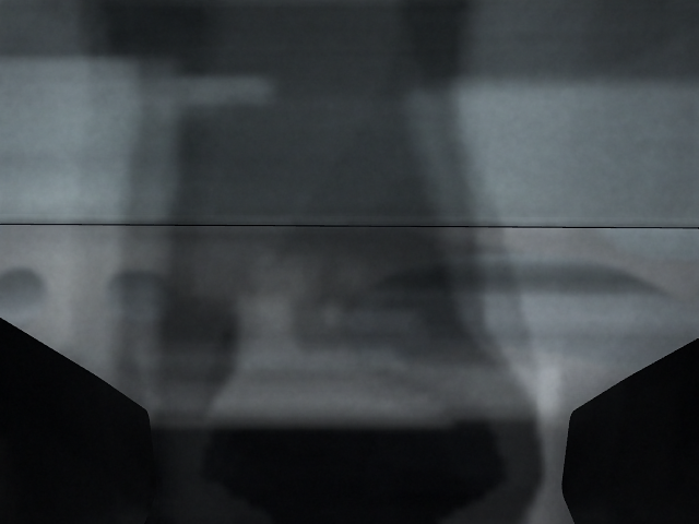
> Distance of the surface at (694, 109) from the lens? Tell me briefly.
The surface at (694, 109) sits 99 millimeters from the camera.
> What distance separates the surface at (636, 48) from the camera? Tell me briefly.
The range from the camera to the surface at (636, 48) is 98 millimeters.
> does the surface at (668, 448) sit further than 44 millimeters away from the lens
Return a boolean.
true
> 57 millimeters — is the surface at (232, 275) closer than that to the camera? Return a boolean.
false
> What is the depth value of the surface at (166, 36)? Tell me briefly.
The depth of the surface at (166, 36) is 97 millimeters.
> Estimate the distance that separates the surface at (232, 275) and the surface at (166, 36). Tell me briefly.
Measured point to point, the surface at (232, 275) and the surface at (166, 36) are 33 millimeters apart.
